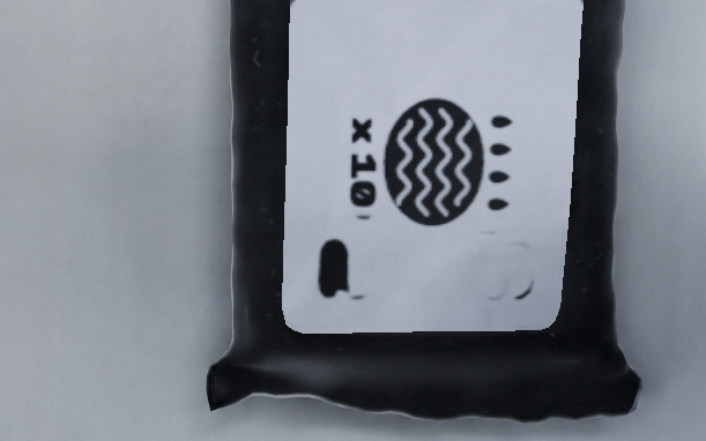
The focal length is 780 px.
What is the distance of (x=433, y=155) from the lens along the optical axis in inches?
5.71

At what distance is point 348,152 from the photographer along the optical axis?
147 mm

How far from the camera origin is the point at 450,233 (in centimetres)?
14.6

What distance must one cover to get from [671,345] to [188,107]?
0.409 ft

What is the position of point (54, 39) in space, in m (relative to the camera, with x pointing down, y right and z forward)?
(-0.042, -0.068, 0.184)

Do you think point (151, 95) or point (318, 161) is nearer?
point (318, 161)

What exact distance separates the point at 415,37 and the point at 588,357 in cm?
7.2

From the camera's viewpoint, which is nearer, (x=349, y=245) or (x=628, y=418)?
(x=349, y=245)

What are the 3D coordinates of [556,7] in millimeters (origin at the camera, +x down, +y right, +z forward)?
(-40, 38, 144)

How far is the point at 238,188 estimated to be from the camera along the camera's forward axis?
6.26 inches

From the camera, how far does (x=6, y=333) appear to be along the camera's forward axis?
0.187 m

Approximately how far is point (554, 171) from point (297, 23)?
0.184 feet

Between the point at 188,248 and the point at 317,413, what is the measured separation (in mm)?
49

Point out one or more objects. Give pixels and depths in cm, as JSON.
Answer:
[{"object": "black packet", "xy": [493, 256], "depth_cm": 14.7}]

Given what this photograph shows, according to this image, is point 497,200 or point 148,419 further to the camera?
point 148,419

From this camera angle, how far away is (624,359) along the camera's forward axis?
15.9 cm

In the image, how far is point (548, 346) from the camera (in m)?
0.152

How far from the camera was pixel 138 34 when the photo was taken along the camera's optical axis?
18.3cm
